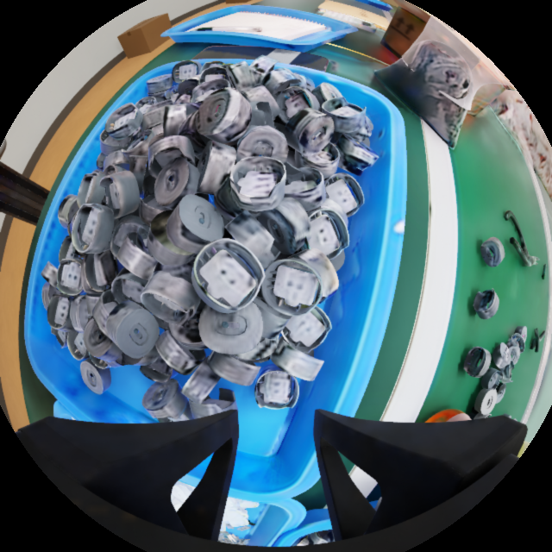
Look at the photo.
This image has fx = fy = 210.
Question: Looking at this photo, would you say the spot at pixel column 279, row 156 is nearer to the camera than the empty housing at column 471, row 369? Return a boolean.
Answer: True

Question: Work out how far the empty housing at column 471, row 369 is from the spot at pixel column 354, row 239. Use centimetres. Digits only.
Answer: 17.5

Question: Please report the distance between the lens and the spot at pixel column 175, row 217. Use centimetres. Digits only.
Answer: 7.9

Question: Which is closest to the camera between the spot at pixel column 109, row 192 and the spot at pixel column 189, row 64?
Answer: spot at pixel column 109, row 192

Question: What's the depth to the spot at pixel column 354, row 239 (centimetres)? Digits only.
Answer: 12.6

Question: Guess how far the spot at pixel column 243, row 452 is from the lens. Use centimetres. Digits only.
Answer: 11.0

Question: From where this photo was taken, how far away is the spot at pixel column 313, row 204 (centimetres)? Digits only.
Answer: 10.2

